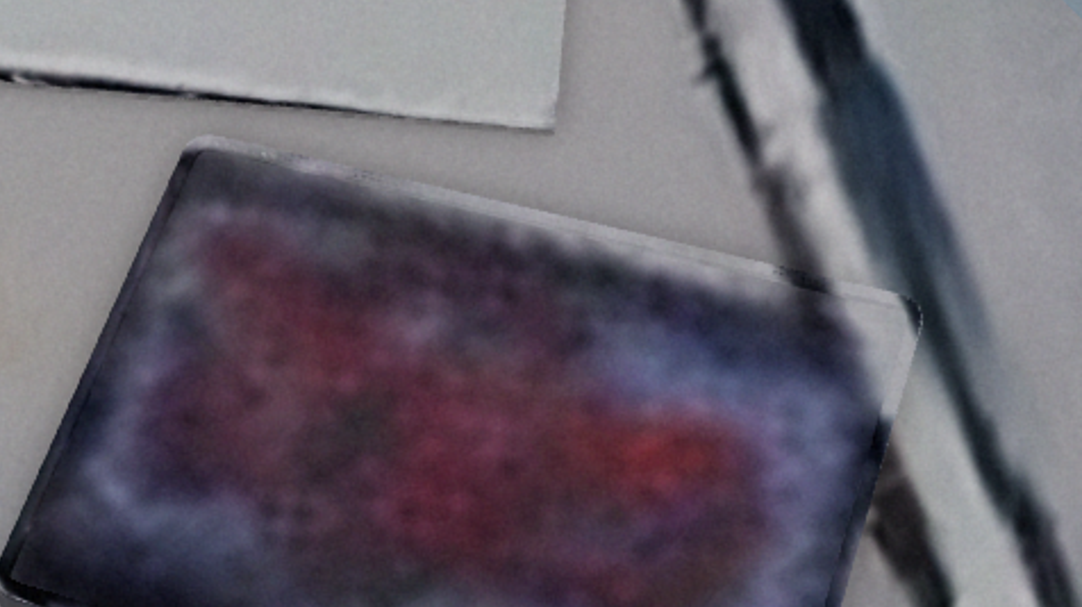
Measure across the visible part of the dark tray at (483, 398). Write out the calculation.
Actual span ≈ 25.3 cm
Edges: (97, 342), (852, 566)
Span in the image = sqrt((852 - 97)^2 + (566 - 342)^2) = 788 px
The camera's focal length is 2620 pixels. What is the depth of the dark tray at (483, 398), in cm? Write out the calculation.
Depth = focal length * actual span / span in the image = 2620 * 25.3 / 788 = 84.1 cm
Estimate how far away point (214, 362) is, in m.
0.860
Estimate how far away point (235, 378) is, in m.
0.857
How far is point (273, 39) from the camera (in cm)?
91.0
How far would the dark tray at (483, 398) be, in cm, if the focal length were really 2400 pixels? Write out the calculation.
Depth = focal length * actual span / span in the image = 2400 * 25.3 / 788 = 77.1 cm
